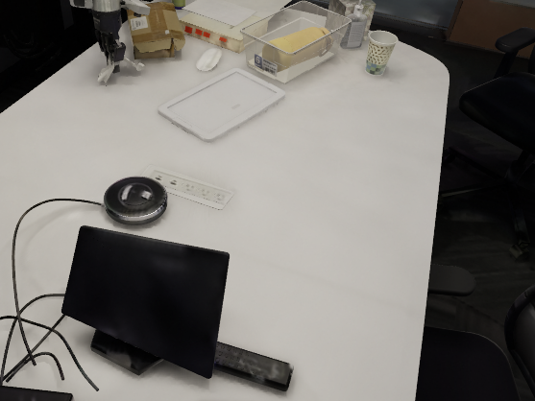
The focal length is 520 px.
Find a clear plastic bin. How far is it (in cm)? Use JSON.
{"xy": [257, 43], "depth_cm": 152.4}
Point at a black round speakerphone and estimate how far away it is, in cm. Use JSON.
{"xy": [132, 208], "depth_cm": 110.5}
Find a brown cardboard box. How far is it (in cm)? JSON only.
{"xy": [146, 35], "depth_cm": 159.7}
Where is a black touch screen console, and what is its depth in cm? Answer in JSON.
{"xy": [163, 318], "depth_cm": 85.6}
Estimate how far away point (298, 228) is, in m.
1.147
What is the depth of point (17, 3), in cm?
227.9
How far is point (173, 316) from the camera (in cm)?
85.3
